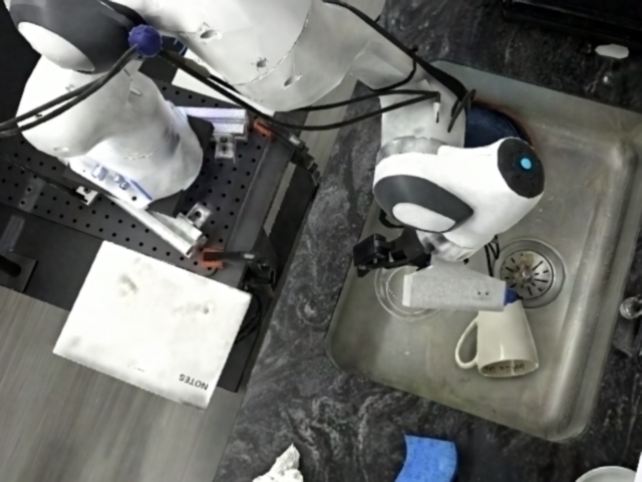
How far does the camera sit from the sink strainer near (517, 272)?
around 136cm
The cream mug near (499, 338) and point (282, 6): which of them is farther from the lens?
the cream mug near (499, 338)
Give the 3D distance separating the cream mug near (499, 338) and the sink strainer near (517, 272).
around 18cm
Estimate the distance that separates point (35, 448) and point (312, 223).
around 121cm
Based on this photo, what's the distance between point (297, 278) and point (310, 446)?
around 25cm
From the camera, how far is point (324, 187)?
around 125cm
